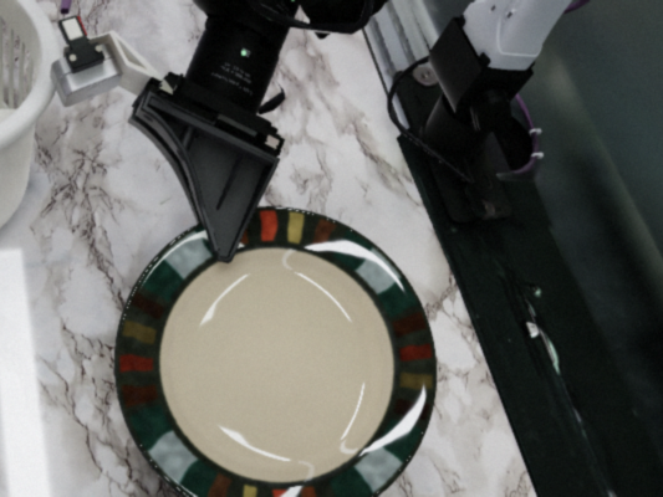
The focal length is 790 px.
Which of pixel (159, 429) or pixel (644, 495) is the shorter distance from the camera?
pixel (159, 429)
How far apart are pixel (159, 429) and the beige plate at (205, 392) in real space, point to point (m)?
approx. 0.044 m
Say which is nearer to the lens: the beige plate at (205, 392) or pixel (270, 190).
the beige plate at (205, 392)
How much farther than pixel (176, 300) is pixel (491, 442) from the camera (m)?
approx. 0.133 m
How far from pixel (270, 190) is pixel (644, 495) (m)?
approx. 0.427 m
Depth estimate for pixel (610, 362), please. Give it in m.
approx. 0.739 m
How far does the camera sit from pixel (133, 98) (m)?
approx. 0.766 m
